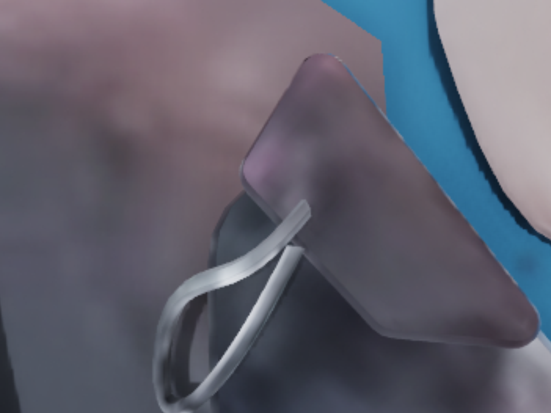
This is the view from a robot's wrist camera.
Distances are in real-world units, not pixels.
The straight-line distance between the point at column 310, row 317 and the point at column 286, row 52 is five centimetres.
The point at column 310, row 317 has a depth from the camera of thirteen centimetres.
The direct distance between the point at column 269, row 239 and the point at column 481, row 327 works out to three centimetres.
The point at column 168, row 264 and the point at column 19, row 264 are two centimetres apart.
